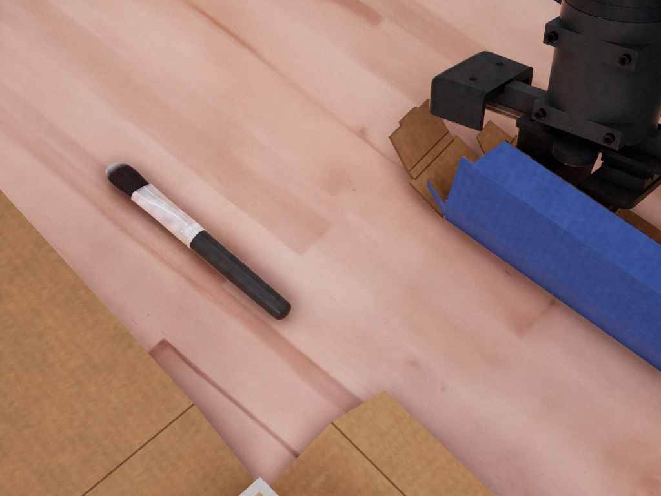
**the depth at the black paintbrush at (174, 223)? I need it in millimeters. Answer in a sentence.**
It's roughly 548 millimetres from the lens.

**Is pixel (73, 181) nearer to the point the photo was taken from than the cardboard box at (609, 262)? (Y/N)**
N.

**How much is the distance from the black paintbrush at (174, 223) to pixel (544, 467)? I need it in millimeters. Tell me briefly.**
~234 millimetres

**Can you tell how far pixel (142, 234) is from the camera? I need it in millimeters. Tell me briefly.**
Approximately 558 millimetres.

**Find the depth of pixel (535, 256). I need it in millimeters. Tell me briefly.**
530 millimetres or so.

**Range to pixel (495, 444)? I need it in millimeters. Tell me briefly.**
Around 512 millimetres.

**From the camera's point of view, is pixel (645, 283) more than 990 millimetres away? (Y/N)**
N.

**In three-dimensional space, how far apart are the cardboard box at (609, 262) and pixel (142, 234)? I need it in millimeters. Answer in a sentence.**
I'd say 251 millimetres.

